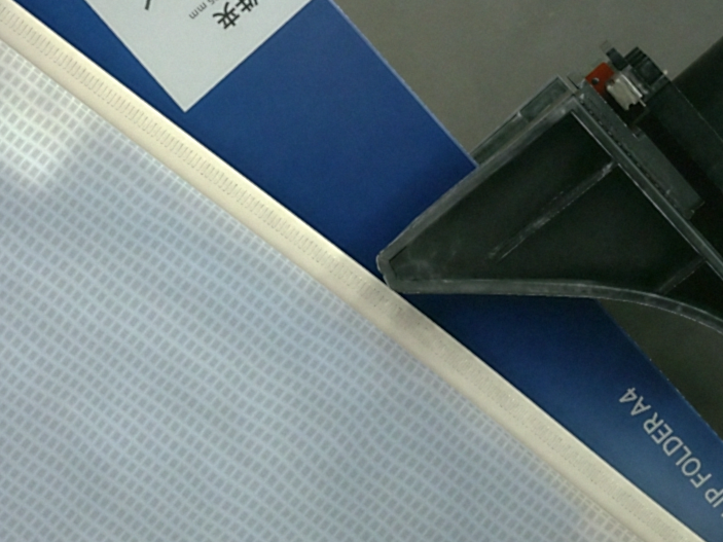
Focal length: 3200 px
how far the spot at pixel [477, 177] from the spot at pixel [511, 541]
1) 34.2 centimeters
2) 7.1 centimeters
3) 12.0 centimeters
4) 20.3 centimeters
3
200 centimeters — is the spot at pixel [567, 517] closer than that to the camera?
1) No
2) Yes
2
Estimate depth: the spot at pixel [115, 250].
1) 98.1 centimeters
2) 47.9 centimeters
1
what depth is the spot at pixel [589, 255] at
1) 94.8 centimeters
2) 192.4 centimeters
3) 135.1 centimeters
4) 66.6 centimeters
1
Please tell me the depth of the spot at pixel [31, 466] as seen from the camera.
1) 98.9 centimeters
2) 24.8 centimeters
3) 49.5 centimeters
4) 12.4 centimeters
1
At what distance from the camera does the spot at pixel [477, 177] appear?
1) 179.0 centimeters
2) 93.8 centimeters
2
